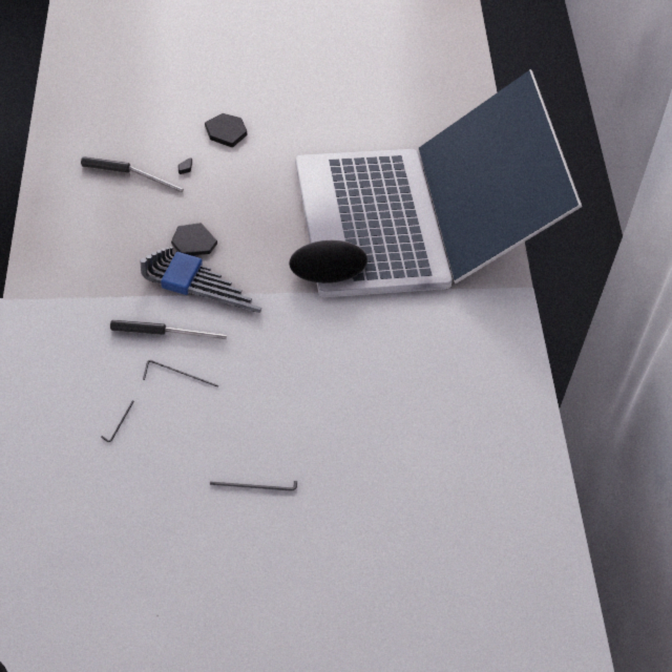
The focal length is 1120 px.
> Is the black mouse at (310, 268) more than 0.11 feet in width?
yes
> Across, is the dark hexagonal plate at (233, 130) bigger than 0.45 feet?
no
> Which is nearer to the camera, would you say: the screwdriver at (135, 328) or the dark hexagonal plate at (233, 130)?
The screwdriver is closest.
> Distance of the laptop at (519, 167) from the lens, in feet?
Approximately 4.8 feet.
